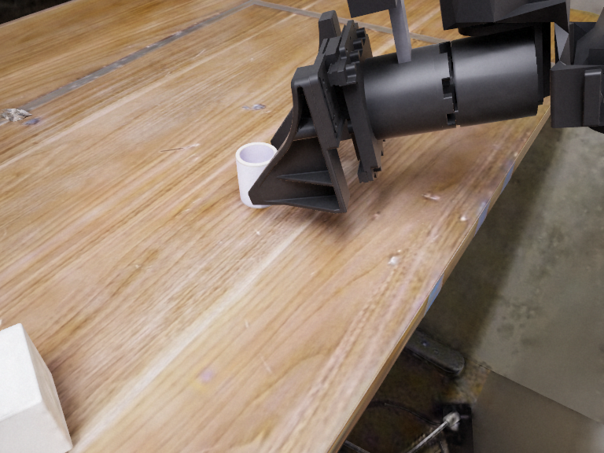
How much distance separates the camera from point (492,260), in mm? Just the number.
1108

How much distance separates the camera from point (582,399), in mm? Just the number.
1177

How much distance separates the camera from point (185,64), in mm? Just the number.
640

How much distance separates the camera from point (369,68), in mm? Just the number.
339

